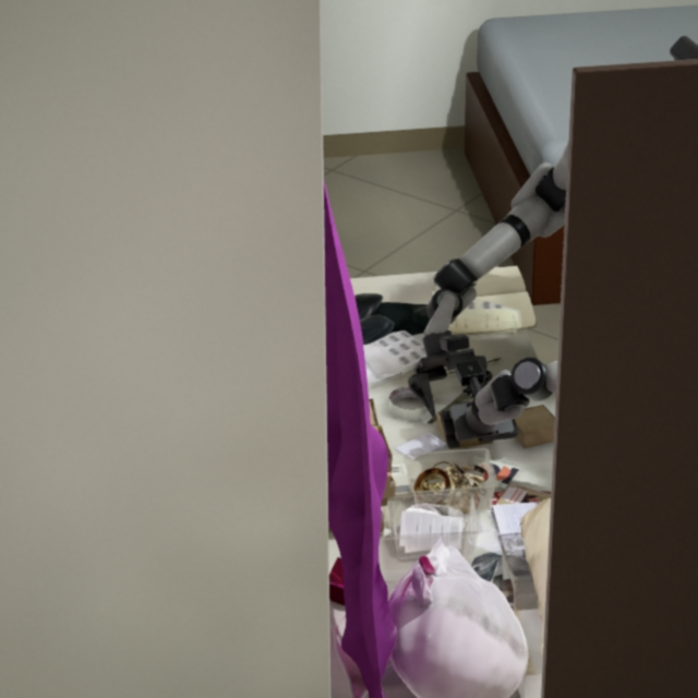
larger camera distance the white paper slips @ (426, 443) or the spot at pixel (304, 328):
The white paper slips @ (426, 443).
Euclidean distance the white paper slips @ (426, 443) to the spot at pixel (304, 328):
1.1 meters.
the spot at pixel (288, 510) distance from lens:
2.9 meters.
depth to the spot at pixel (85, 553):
2.9 meters.
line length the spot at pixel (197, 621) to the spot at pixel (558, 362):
1.0 meters.
